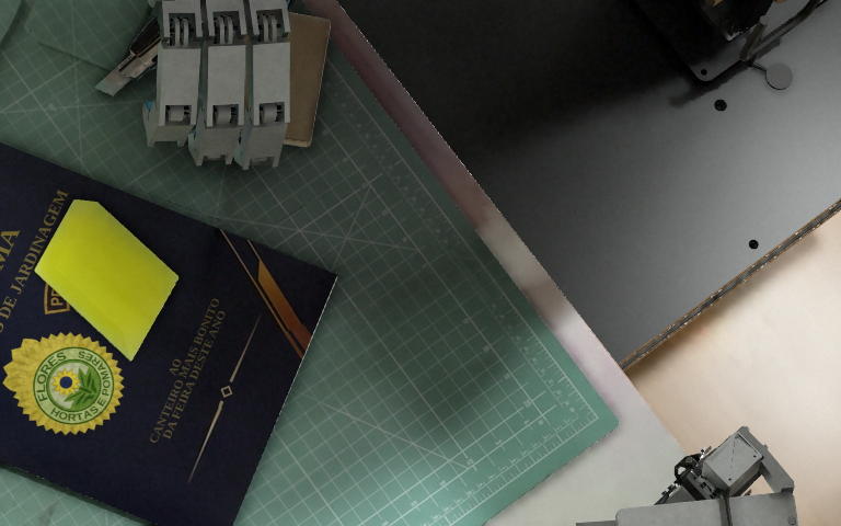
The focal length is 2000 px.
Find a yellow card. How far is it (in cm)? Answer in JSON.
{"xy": [136, 293], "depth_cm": 147.3}
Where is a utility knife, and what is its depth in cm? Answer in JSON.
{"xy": [137, 60], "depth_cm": 152.0}
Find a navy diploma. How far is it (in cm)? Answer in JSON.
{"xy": [188, 372], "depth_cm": 146.4}
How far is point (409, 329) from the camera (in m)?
1.49
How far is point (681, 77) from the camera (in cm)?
203.7
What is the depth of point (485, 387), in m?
1.48
